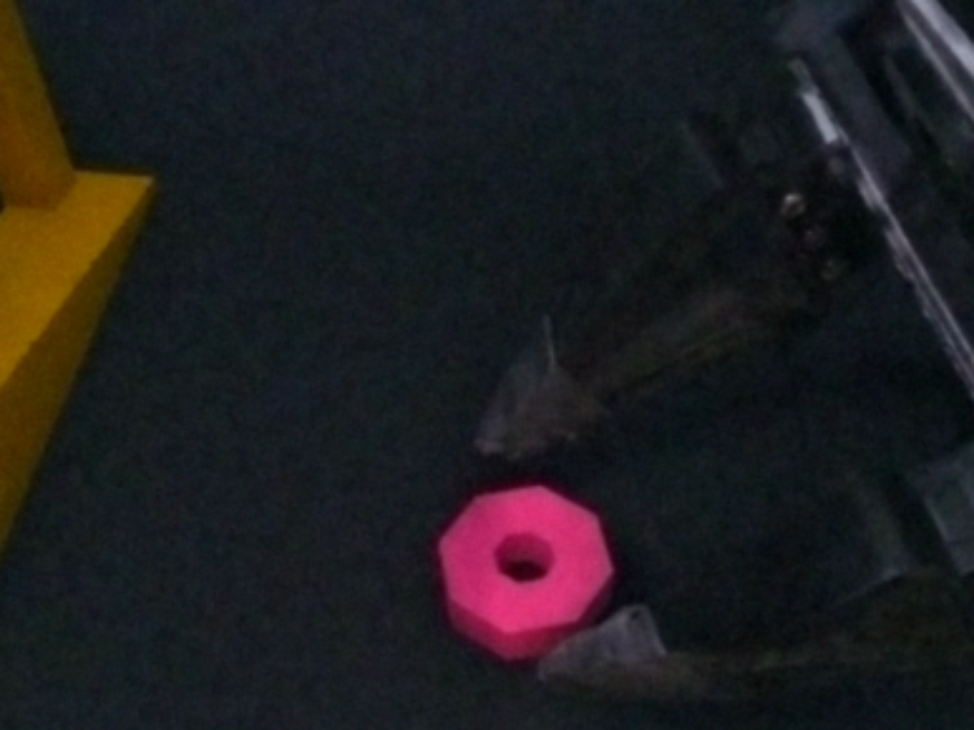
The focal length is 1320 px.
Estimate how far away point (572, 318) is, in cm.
26.9
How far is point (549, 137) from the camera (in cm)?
36.4
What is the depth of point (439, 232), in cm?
34.6
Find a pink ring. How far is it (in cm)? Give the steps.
Pixel: (476, 570)
Edge pixels: (443, 588), (608, 555)
Apparent size = sqrt((608 - 443)**2 + (588 - 555)**2) = 168 px
True size ~ 3.5 cm
Distance from the camera = focal length * true size / apparent size = 1320 * 3.5 / 168 = 27.5 cm
